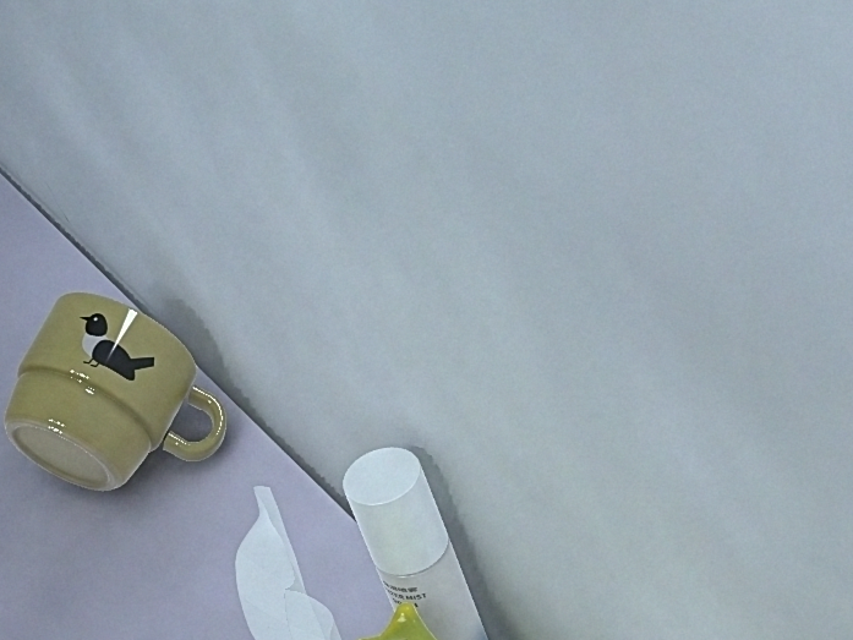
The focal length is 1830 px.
The breadth of the yellow mug at pixel (91,355) is about 82 millimeters.
Measured from the camera, the yellow mug at pixel (91,355) is 920 millimeters away.
